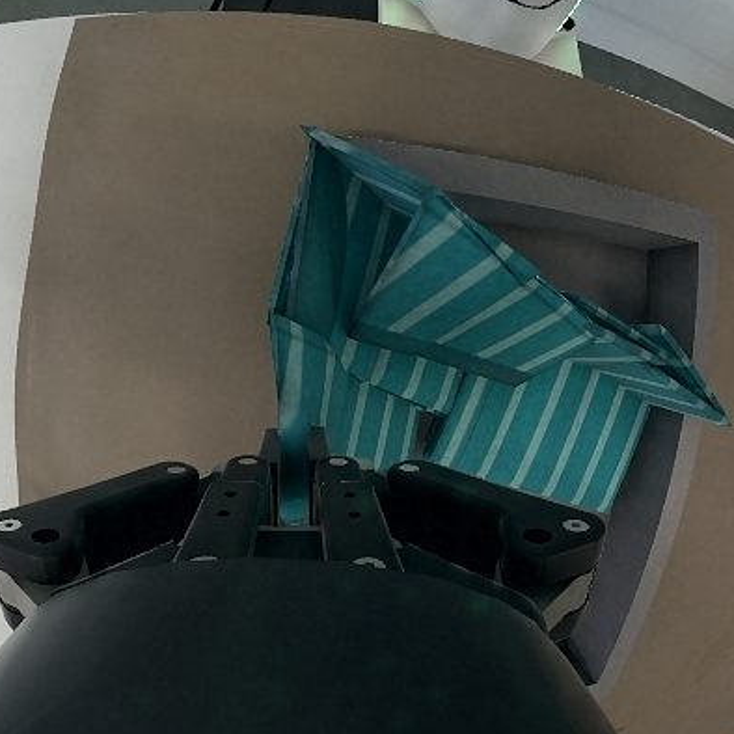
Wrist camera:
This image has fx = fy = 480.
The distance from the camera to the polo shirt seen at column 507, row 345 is nine inches.
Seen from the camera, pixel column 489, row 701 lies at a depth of one inch.
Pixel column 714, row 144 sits thirteen inches from the camera.
